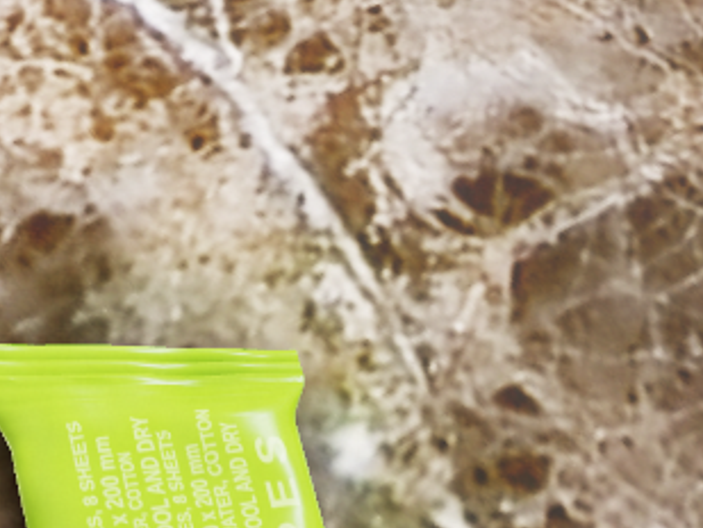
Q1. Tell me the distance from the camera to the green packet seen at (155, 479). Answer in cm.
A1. About 31.2 cm.

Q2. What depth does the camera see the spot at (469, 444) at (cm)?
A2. About 32.6 cm.

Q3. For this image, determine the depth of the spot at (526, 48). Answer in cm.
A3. About 36.4 cm.

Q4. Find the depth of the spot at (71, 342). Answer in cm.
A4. About 33.7 cm.

